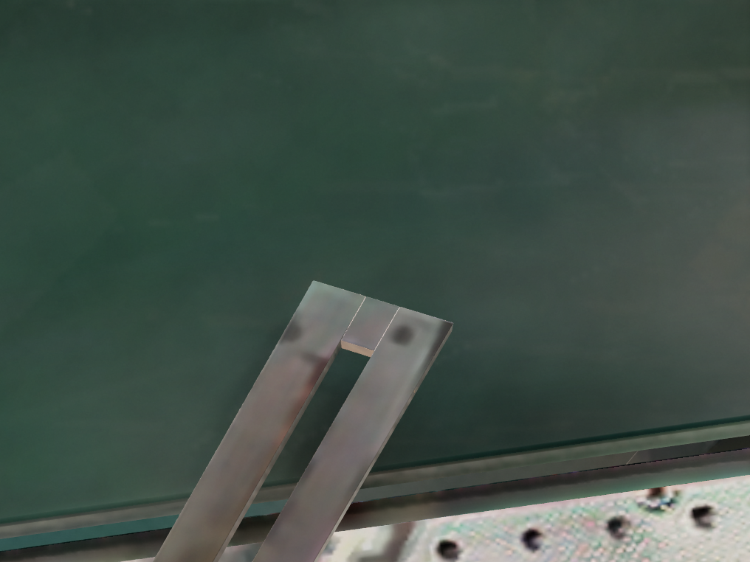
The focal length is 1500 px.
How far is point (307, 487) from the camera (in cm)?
40.1
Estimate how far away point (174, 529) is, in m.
0.40
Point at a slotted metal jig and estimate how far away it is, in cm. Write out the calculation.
Pixel: (398, 372)
Endpoints: (210, 460), (335, 530)
Size in pixels = sqrt((335 - 210)^2 + (530 - 460)^2) = 143 px
Real size: about 3.9 cm
Distance = focal length * real size / size in pixels = 1500 * 3.9 / 143 = 40.9 cm
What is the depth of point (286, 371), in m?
0.41
